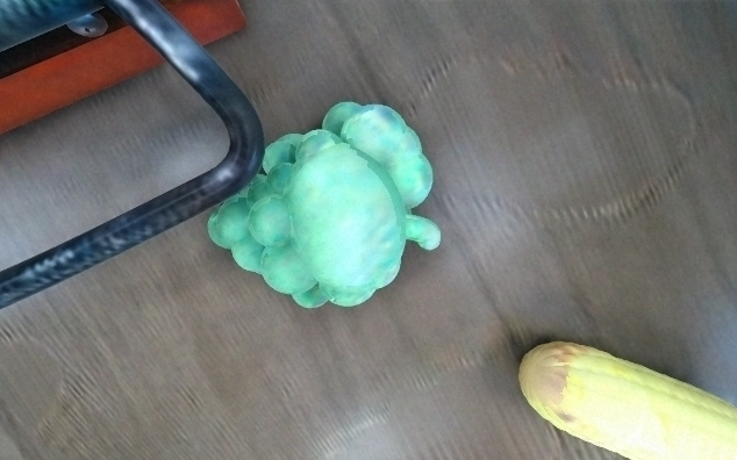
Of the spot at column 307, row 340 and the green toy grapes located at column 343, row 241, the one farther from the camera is the spot at column 307, row 340.
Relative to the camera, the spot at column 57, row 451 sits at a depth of eleven centimetres.
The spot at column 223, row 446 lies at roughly twelve centimetres from the camera.
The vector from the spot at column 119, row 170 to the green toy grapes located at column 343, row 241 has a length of ten centimetres.
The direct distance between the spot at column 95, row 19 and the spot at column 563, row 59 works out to sixteen centimetres.
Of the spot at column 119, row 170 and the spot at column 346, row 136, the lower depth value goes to the spot at column 346, row 136.
